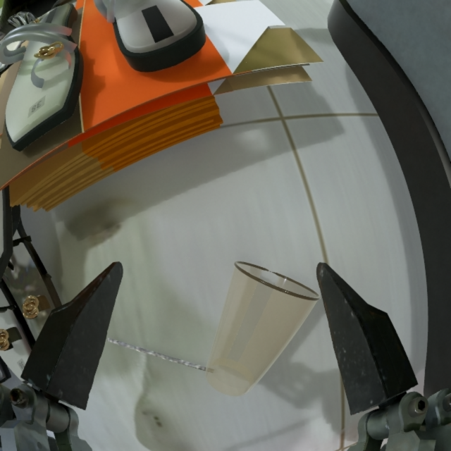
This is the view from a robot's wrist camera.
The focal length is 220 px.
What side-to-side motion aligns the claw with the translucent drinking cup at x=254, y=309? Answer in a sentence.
Measured sideways from the fingers, the position of the translucent drinking cup at x=254, y=309 is 19 millimeters right.
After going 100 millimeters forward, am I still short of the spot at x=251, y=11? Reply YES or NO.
YES.
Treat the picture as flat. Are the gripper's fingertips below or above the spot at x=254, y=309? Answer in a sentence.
The gripper's fingertips appear above the spot at x=254, y=309 in the picture.
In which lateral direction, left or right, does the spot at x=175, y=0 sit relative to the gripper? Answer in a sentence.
Compared with the jaws, the spot at x=175, y=0 is off to the left.
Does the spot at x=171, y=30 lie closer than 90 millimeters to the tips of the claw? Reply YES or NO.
NO.
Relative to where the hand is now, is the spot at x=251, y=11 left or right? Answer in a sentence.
The lateral correction needed for the spot at x=251, y=11 is to the right.
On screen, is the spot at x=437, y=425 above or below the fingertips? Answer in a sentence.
In the frame, the spot at x=437, y=425 is below the fingertips.
